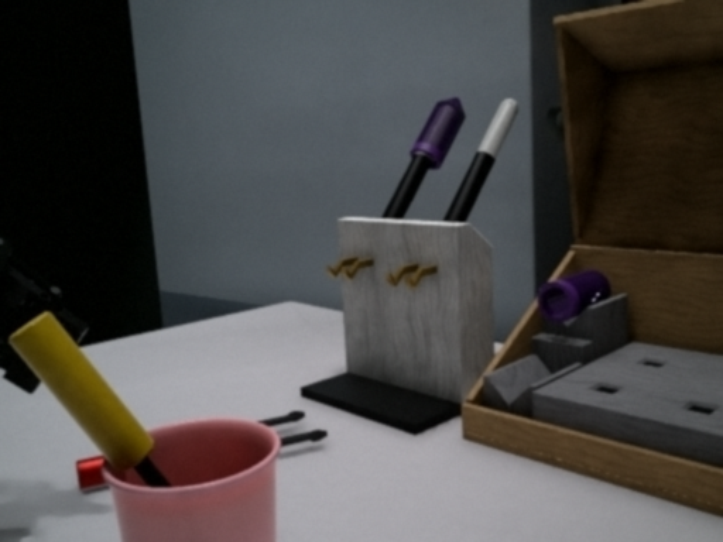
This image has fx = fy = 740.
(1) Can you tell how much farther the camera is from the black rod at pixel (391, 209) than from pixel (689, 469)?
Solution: Approx. 21.4 cm.
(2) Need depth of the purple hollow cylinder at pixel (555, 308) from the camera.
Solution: Approx. 52.6 cm.
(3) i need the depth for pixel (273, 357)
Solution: Approx. 71.2 cm.
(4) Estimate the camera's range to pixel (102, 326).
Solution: Approx. 200.7 cm.
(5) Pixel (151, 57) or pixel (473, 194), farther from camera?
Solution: Pixel (151, 57).
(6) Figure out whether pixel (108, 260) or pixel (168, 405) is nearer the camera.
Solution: Pixel (168, 405).
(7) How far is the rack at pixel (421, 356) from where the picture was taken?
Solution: Approx. 55.8 cm.
